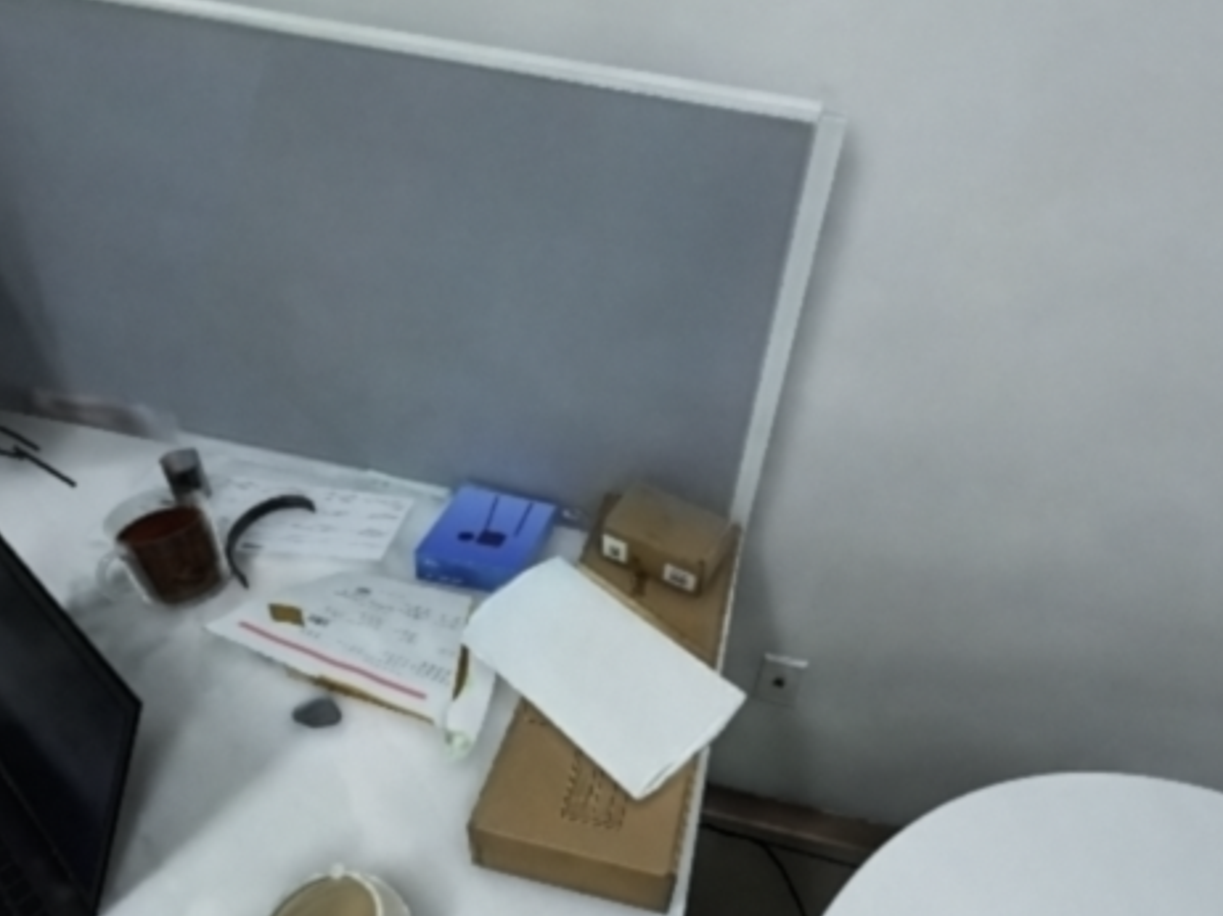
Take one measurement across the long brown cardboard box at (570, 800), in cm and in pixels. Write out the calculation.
Actual size ≈ 17.9 cm
Edge pixels: (487, 776), (684, 833)
Size in pixels = sqrt((684 - 487)^2 + (833 - 776)^2) = 205 px
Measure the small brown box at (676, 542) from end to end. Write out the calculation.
Actual size ≈ 13.6 cm
Edge pixels: (611, 512), (719, 562)
Size in pixels = sqrt((719 - 611)^2 + (562 - 512)^2) = 119 px
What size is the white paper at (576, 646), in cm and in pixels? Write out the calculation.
Actual size ≈ 27.2 cm
Edge pixels: (503, 582), (700, 754)
Size in pixels = sqrt((700 - 503)^2 + (754 - 582)^2) = 262 px
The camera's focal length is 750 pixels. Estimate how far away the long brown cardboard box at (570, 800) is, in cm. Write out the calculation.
Depth = focal length * actual size / size in pixels = 750 * 17.9 / 205 = 65.5 cm
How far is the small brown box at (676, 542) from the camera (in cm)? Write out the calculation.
Depth = focal length * actual size / size in pixels = 750 * 13.6 / 119 = 85.7 cm
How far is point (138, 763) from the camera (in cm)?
72.0
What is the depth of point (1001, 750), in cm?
122.2
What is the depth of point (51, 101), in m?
0.77
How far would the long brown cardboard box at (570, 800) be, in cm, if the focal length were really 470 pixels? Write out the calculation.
Depth = focal length * actual size / size in pixels = 470 * 17.9 / 205 = 41.0 cm
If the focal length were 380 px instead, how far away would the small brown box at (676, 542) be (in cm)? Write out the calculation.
Depth = focal length * actual size / size in pixels = 380 * 13.6 / 119 = 43.4 cm
